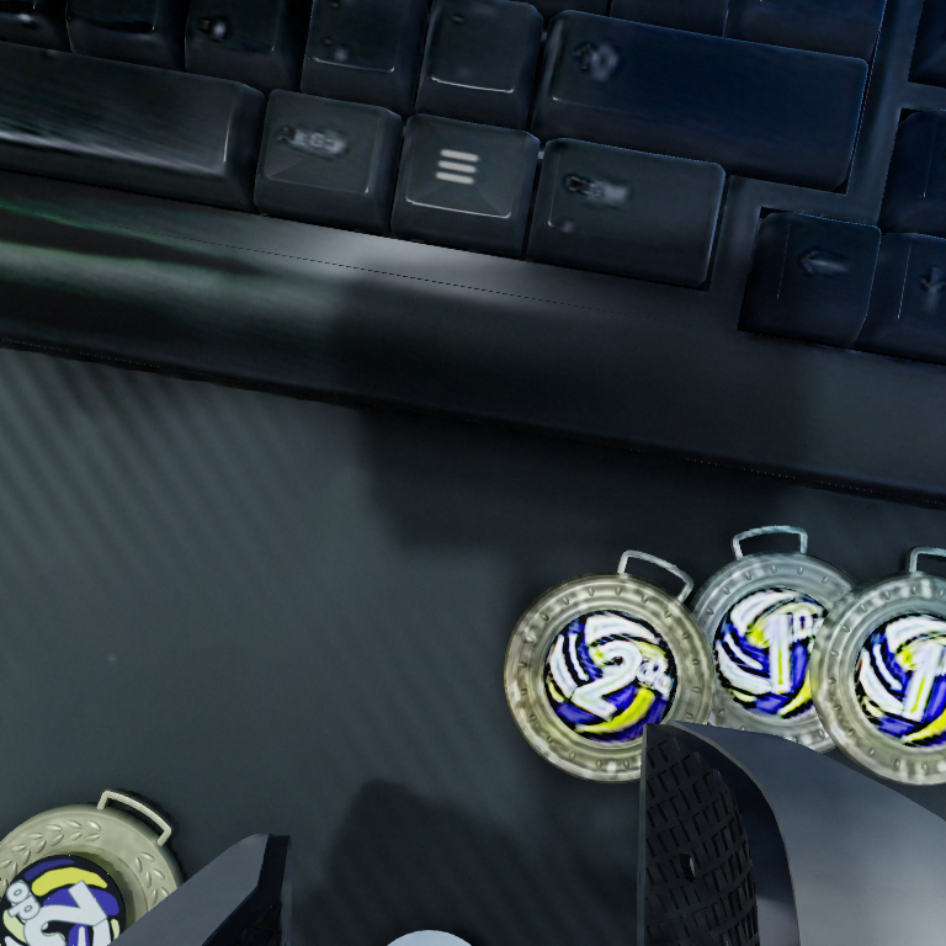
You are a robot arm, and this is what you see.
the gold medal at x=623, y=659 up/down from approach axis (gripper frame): 0.8 inches up.
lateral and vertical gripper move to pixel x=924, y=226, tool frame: 2.9 inches right, then 3.6 inches up.
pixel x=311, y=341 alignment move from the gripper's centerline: 1.0 inches left, then 3.0 inches up.
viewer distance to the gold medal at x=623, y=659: 4.4 inches.
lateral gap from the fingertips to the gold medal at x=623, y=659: 1.1 inches right.
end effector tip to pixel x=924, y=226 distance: 4.7 inches.
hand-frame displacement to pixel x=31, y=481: 3.1 inches left, then 2.0 inches up, then 1.2 inches forward.
